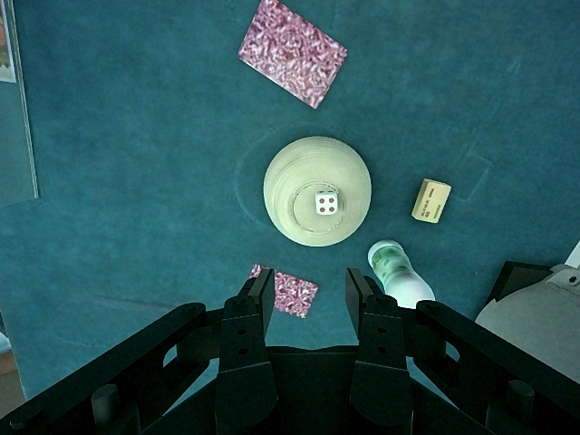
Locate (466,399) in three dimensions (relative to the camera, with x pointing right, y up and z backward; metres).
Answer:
(0.055, -0.056, -0.077)

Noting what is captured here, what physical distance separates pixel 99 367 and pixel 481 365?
107 millimetres

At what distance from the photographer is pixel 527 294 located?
10.94 inches

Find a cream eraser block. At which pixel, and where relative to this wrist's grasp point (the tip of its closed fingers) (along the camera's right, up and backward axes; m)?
[430, 208], offset (0.136, 0.049, -0.116)

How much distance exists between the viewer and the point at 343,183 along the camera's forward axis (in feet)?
0.729

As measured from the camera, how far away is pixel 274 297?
0.150 m

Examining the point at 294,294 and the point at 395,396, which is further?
the point at 294,294

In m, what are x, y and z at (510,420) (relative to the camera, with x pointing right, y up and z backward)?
(0.053, -0.048, -0.059)

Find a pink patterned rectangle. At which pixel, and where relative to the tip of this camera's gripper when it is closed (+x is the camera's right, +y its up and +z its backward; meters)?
(300, 67), offset (-0.001, 0.178, -0.091)

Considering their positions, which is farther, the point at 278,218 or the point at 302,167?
the point at 278,218

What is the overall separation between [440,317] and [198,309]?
9.1 centimetres

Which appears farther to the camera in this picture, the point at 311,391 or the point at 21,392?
the point at 21,392

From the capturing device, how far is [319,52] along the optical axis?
9.15 inches

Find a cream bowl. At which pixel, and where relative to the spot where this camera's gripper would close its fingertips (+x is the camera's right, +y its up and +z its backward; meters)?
(334, 168), offset (0.028, 0.083, -0.075)

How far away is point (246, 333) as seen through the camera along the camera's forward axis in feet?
0.255

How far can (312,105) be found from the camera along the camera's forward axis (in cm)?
24.9

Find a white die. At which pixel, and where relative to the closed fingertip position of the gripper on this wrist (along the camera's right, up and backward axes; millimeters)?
(326, 205), offset (18, 50, -61)

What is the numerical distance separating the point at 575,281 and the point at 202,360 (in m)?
0.400

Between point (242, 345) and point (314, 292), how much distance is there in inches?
10.35

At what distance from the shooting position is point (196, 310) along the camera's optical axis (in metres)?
0.103

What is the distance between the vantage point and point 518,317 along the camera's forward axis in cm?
27.0
